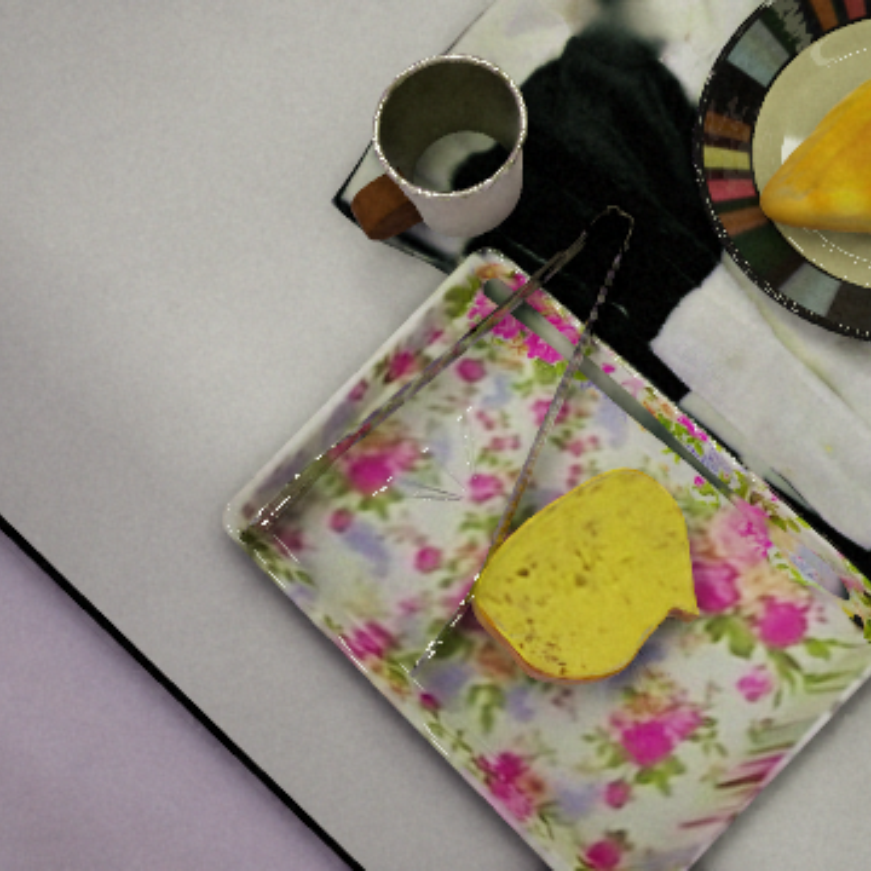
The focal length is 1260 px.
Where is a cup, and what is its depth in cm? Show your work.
Location: (395, 204)
Edge pixels: (439, 56), (439, 231)
Span in the image = 231 - 56 = 175 px
True span ≈ 9.5 cm
Depth = focal length · true span / span in the image = 1260 · 9.5 / 175 = 68.4 cm
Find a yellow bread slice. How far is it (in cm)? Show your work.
Location: (555, 581)
Edge pixels: (502, 645), (684, 518)
Span in the image = √((684 - 502)² + (645 - 518)²) = 222 px
True span ≈ 11.4 cm
Depth = focal length · true span / span in the image = 1260 · 11.4 / 222 = 64.7 cm
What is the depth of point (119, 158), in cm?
76.6
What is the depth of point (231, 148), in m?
0.756
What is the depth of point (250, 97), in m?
0.761
